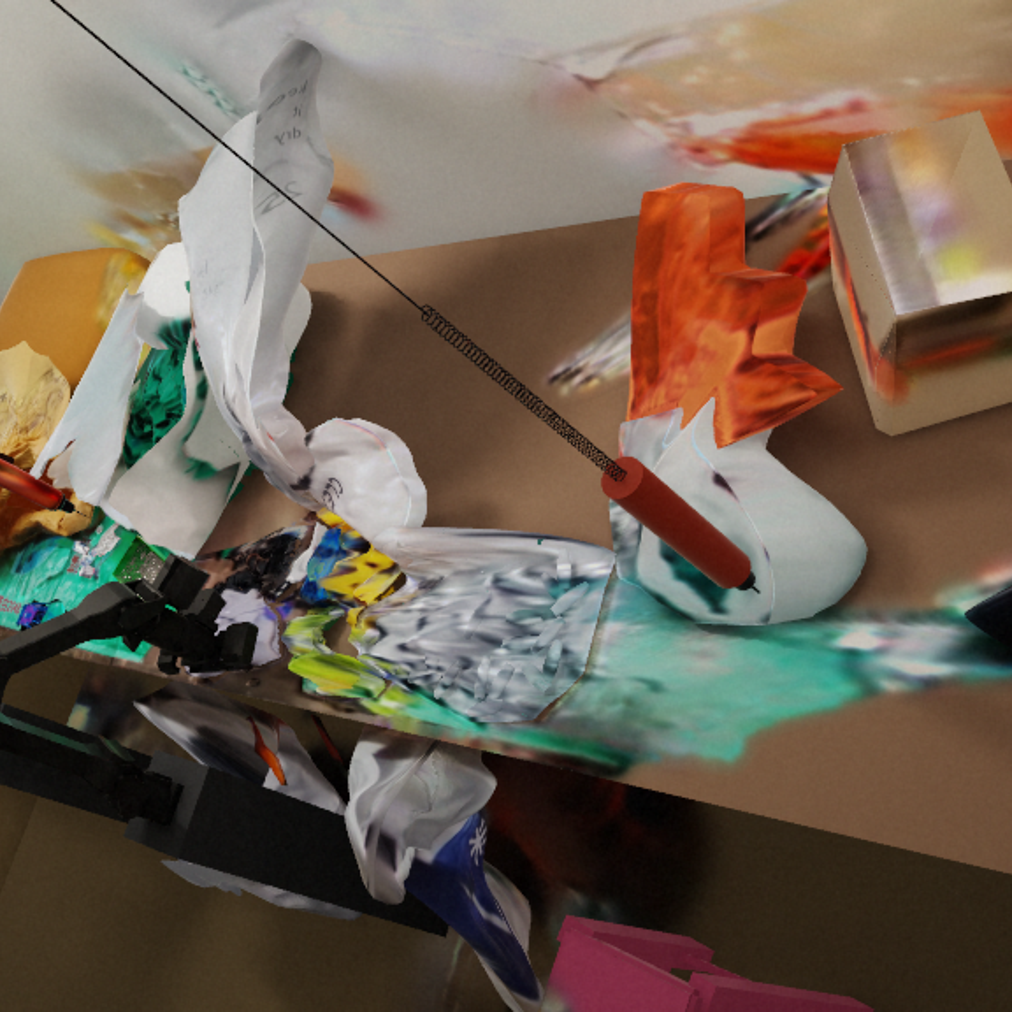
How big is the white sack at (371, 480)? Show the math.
Actual size ≈ 21.1 cm
Edge pixels: (305, 435), (425, 518)
Size in the image = √((425 − 305)² + (518 − 435)²) = 146 px
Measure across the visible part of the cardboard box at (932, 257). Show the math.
Actual size ≈ 30.1 cm
Edge pixels: (896, 130), (977, 410)
Size in the image = √((977 − 896)² + (410 − 130)²) = 291 px
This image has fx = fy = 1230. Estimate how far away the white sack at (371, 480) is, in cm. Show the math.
Distance from the camera = focal length × actual size ÷ size in the image = 1230 × 21.1 ÷ 146 = 177.8 cm
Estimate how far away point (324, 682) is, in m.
1.747
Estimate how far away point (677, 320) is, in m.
1.481
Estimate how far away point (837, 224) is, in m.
1.326
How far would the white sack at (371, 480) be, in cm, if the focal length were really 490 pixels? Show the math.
Distance from the camera = focal length × actual size ÷ size in the image = 490 × 21.1 ÷ 146 = 70.8 cm
